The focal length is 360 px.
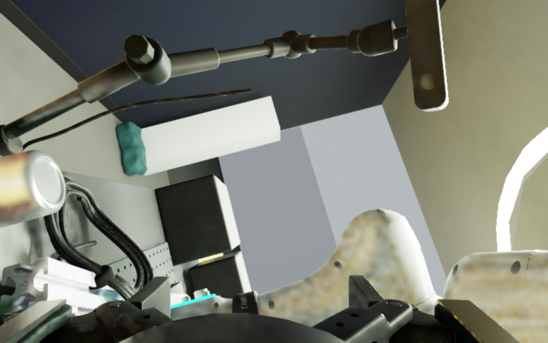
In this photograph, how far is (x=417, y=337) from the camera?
12.2 cm

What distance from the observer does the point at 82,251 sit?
0.480m

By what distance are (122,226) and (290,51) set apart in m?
0.410

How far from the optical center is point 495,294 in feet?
1.226

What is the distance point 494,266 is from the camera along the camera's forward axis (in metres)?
0.391

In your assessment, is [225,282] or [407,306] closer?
[407,306]

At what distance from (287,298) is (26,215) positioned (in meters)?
0.332

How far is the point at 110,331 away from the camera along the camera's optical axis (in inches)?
4.48

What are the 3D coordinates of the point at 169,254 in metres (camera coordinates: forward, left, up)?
(0.825, 0.238, -0.189)

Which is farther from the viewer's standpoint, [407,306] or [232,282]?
[232,282]

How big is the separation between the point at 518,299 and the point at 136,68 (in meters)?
0.438

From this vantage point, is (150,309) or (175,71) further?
(175,71)

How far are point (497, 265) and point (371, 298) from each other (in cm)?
32.5

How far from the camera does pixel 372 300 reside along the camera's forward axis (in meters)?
0.139

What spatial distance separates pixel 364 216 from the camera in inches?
20.54

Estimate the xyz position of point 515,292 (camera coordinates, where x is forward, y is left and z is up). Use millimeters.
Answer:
(360, -239, -120)

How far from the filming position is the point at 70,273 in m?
0.343

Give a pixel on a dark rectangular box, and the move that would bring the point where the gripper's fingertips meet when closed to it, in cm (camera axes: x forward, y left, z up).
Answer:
(185,204), offset (68.7, 20.5, -1.9)
